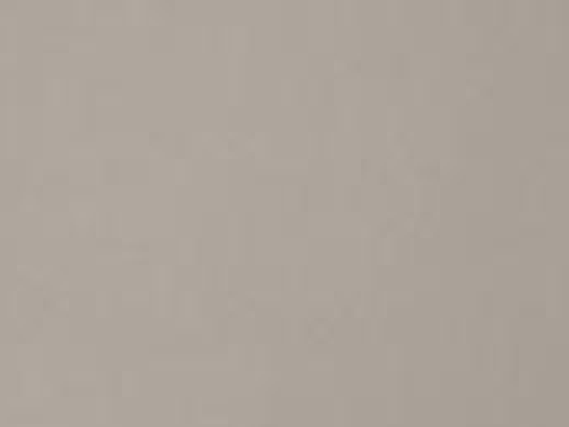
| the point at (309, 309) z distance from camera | 12.3 cm |
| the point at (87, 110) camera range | 12.3 cm |
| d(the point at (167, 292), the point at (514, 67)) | 3.7 cm |
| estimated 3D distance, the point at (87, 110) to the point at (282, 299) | 2.4 cm |
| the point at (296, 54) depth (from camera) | 12.7 cm |
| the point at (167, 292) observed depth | 12.1 cm |
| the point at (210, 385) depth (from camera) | 12.0 cm |
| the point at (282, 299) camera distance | 12.3 cm |
